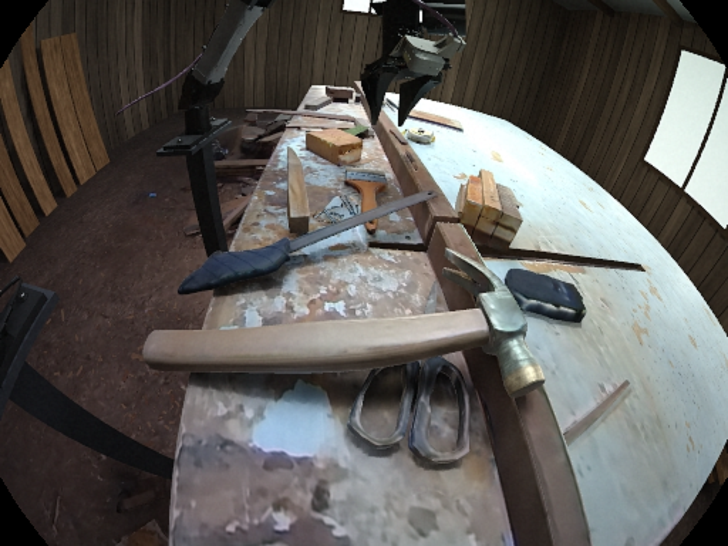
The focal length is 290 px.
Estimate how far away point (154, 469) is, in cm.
37.8
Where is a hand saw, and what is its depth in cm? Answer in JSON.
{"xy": [201, 280], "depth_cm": 24.6}
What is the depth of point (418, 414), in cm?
18.7
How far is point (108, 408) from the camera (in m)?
0.703
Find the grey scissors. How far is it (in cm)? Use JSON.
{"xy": [435, 364], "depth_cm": 21.9}
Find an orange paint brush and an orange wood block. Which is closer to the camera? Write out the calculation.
Orange paint brush: pixel (360, 177), depth ≈ 44.3 cm
Orange wood block: pixel (320, 144), depth ≈ 50.1 cm
Depths: 44.3 < 50.1
Closer to the camera: orange paint brush
